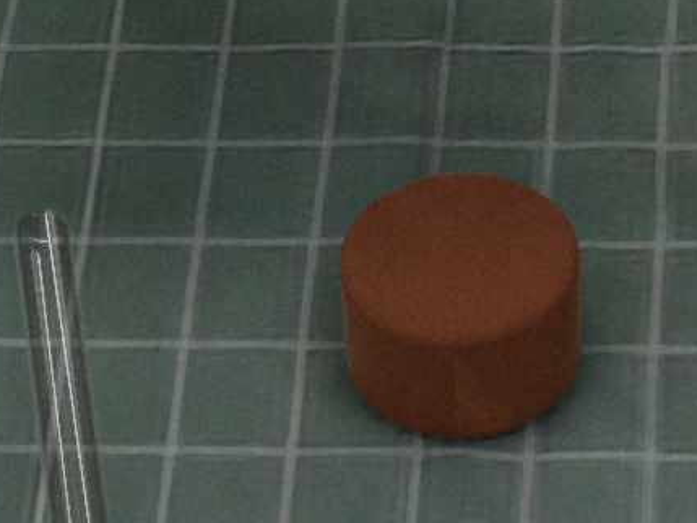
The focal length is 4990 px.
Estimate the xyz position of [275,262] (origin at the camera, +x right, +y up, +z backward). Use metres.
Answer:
(-0.024, 0.000, -1.658)

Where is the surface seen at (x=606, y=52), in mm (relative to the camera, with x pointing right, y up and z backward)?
(89, 72, -1719)

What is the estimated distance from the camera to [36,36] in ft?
5.725

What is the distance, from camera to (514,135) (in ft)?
5.556

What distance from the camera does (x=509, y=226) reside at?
1.594 m

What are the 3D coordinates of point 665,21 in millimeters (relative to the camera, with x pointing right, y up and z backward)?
(109, 83, -1729)

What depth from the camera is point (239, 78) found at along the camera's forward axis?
1723 mm

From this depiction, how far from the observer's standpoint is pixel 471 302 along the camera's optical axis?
61.84 inches

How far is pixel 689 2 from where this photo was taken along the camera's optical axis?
1735mm

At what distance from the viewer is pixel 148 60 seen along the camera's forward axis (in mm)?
1732

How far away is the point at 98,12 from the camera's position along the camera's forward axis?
175.2cm

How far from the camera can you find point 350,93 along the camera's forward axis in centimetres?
171.4
